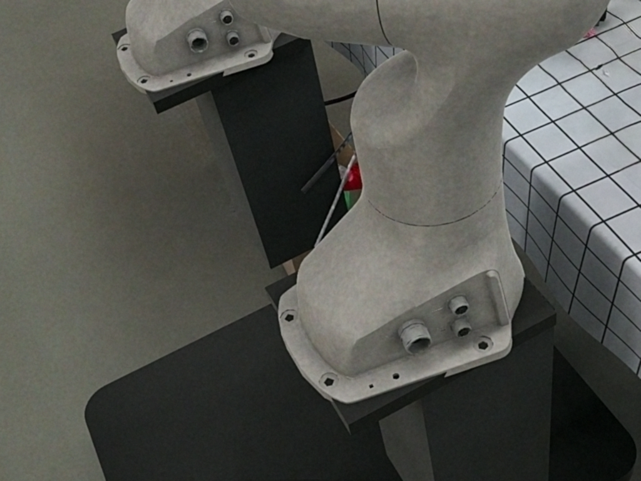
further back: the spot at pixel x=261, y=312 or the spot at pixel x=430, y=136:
the spot at pixel x=261, y=312
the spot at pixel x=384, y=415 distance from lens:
0.744 m
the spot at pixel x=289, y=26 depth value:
0.577 m
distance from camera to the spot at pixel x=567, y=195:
0.869 m
